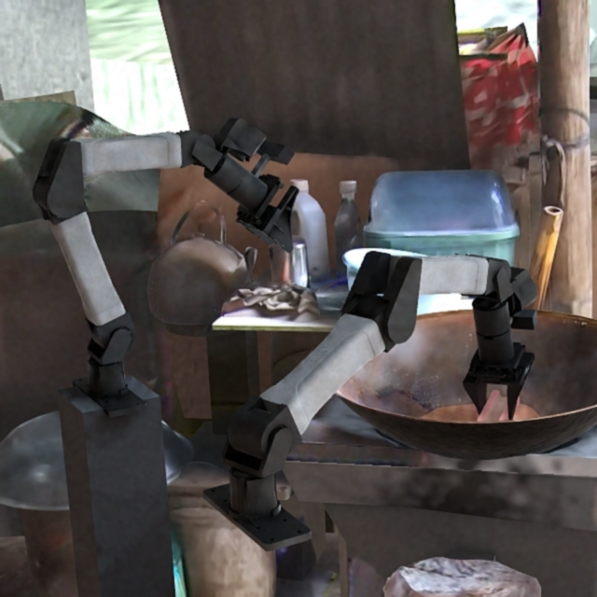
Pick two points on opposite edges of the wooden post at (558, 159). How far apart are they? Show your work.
Actual size ≈ 10.2 cm
Edge pixels: (541, 159), (590, 159)
Apparent size = 590 - 541 = 49 px
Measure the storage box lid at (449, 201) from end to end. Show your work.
Actual size ≈ 30.5 cm
Edge pixels: (369, 205), (511, 199)
Apparent size = √((511 - 369)² + (205 - 199)²) = 142 px
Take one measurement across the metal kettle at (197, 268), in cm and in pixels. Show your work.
Actual size ≈ 23.9 cm
Edge pixels: (152, 314), (225, 241)
Apparent size = √((225 - 152)² + (314 - 241)²) = 103 px
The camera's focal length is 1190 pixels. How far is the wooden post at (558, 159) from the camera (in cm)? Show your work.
Distance from the camera = focal length × actual size / apparent size = 1190 × 10.2 / 49 = 247.7 cm
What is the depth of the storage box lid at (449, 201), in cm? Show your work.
Distance from the camera = focal length × actual size / apparent size = 1190 × 30.5 / 142 = 255.6 cm
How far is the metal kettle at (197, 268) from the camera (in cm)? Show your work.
Distance from the camera = focal length × actual size / apparent size = 1190 × 23.9 / 103 = 276.1 cm
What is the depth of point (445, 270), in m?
1.789
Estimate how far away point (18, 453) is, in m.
2.639
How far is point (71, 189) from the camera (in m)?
1.944
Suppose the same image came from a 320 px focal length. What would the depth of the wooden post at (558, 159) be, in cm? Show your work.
Distance from the camera = focal length × actual size / apparent size = 320 × 10.2 / 49 = 66.6 cm
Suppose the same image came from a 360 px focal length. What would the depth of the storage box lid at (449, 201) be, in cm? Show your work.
Distance from the camera = focal length × actual size / apparent size = 360 × 30.5 / 142 = 77.3 cm
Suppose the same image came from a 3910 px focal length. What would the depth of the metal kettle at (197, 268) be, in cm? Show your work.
Distance from the camera = focal length × actual size / apparent size = 3910 × 23.9 / 103 = 907.3 cm
